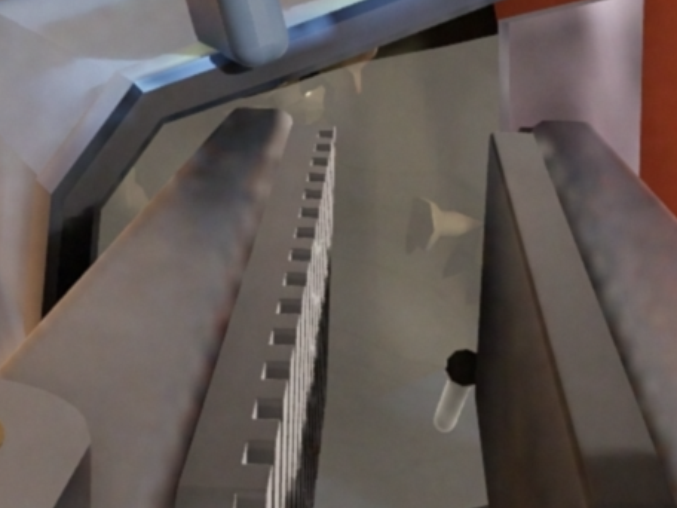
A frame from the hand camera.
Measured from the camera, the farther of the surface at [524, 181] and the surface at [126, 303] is the surface at [524, 181].
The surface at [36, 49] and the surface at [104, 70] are 2 centimetres apart.
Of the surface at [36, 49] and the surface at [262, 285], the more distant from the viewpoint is the surface at [36, 49].
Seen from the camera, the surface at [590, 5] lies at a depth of 12 centimetres.
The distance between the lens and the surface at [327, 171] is 10 centimetres.
